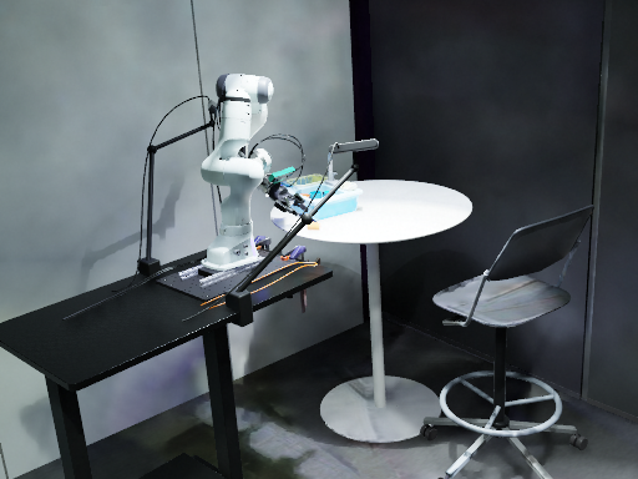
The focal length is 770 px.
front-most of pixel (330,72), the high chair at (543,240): The high chair at (543,240).
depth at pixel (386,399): 3.88 m.
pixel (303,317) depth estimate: 4.42 m.
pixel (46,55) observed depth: 3.16 m.
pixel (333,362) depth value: 4.31 m.
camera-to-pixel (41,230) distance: 3.31 m.
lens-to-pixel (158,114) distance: 3.55 m.
